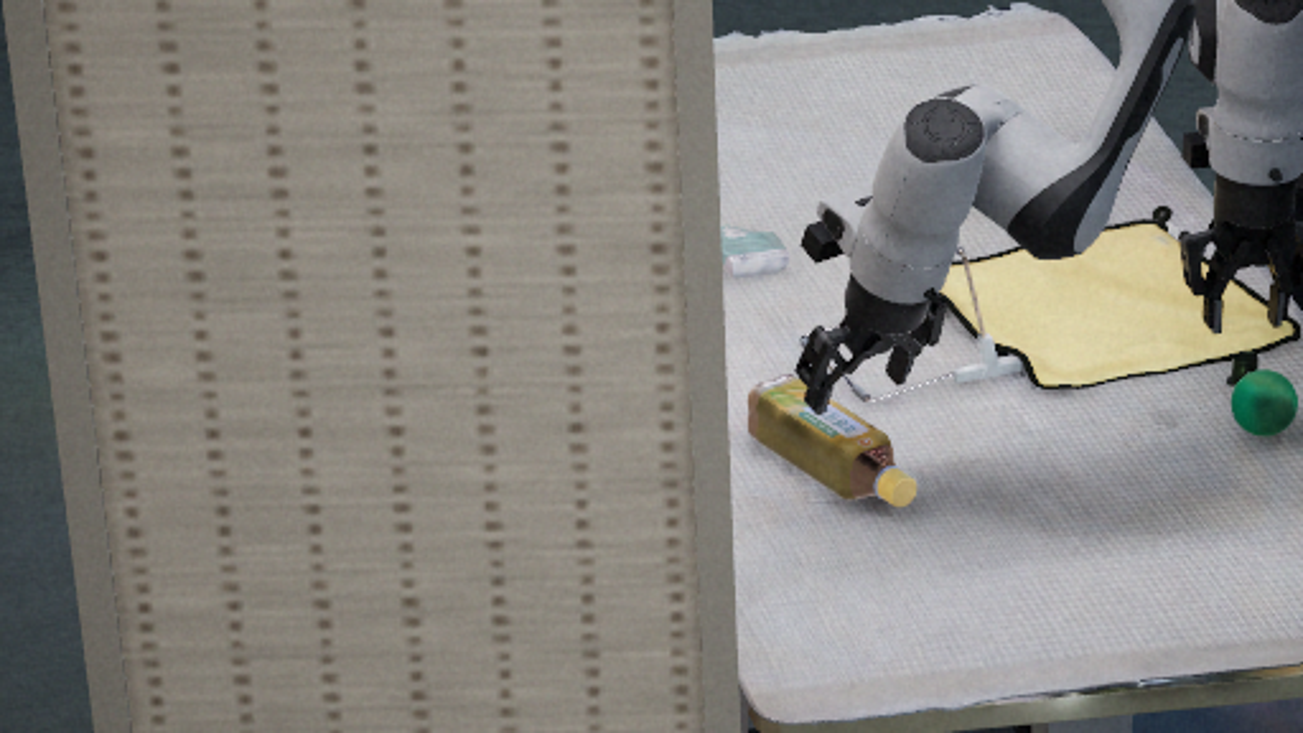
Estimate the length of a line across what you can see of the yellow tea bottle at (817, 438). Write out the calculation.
Physical size ~ 6.9 cm
Edge pixels: (798, 467), (840, 404)
Size in pixels = sqrt((840 - 798)**2 + (467 - 404)**2) = 76 px
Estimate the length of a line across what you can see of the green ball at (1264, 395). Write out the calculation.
Physical size ~ 6.1 cm
Edge pixels: (1264, 369), (1264, 435)
Size in pixels = 435 - 369 = 66 px
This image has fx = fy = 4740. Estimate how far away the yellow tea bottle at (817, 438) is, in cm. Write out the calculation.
Depth = focal length * physical size / size in pixels = 4740 * 6.9 / 76 = 430.3 cm
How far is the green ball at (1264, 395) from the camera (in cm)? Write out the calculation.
Depth = focal length * physical size / size in pixels = 4740 * 6.1 / 66 = 438.1 cm
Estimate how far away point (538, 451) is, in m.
3.616
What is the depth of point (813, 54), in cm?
517.4
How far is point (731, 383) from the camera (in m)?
4.500
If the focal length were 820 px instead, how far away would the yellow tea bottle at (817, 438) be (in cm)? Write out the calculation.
Depth = focal length * physical size / size in pixels = 820 * 6.9 / 76 = 74.4 cm
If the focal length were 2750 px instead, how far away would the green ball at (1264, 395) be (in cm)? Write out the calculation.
Depth = focal length * physical size / size in pixels = 2750 * 6.1 / 66 = 254.2 cm
